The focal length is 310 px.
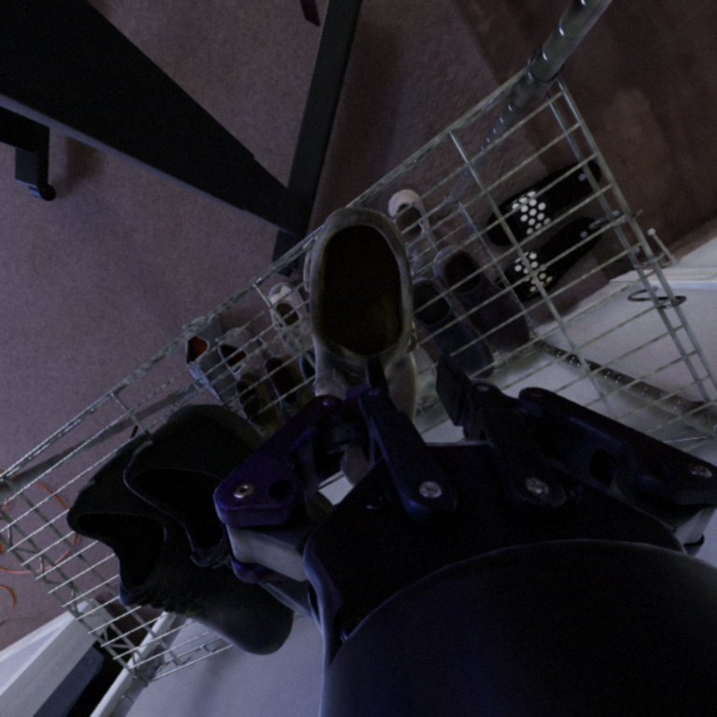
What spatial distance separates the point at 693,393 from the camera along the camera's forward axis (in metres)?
0.41

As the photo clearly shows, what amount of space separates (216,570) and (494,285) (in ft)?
2.19

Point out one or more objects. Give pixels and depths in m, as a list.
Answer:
- shoe rack (549, 65): 0.245 m

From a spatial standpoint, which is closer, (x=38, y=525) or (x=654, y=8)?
(x=654, y=8)

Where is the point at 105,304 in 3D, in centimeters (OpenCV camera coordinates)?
(-81.7, -17.3, 100.5)

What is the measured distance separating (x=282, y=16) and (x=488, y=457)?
3.669 ft

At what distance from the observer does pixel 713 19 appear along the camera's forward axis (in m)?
0.68

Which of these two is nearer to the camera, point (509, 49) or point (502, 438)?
point (502, 438)

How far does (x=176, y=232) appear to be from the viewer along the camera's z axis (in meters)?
0.92

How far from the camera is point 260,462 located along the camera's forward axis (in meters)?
0.09

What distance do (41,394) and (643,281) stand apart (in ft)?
5.41

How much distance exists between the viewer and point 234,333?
0.35 metres

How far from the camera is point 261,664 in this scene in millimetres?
468

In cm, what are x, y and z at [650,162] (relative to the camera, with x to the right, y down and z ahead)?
(70.5, -47.3, 75.4)

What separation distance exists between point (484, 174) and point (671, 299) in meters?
0.65

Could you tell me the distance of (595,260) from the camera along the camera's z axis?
0.81 m

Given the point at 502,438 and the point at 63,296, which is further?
the point at 63,296

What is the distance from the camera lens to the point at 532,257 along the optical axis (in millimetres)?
783
